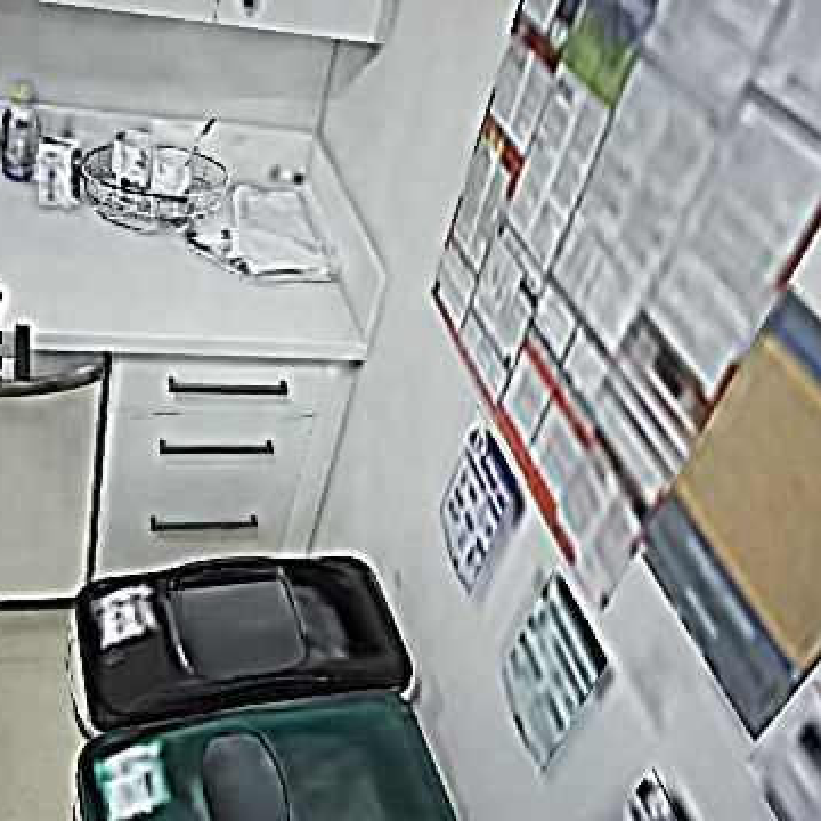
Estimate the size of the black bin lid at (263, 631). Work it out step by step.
Physical size ≈ 53.1 cm
Edges: (80, 654), (391, 615)
Size in the image = √((391 - 80)² + (654 - 615)²) = 313 px
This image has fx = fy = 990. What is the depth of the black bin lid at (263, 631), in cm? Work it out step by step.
Distance from the camera = focal length × physical size / size in the image = 990 × 53.1 / 313 = 168.0 cm
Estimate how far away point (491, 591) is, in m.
1.432
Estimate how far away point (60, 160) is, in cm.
208.1
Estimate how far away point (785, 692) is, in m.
0.875
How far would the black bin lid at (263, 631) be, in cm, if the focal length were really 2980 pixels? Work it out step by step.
Distance from the camera = focal length × physical size / size in the image = 2980 × 53.1 / 313 = 505.6 cm
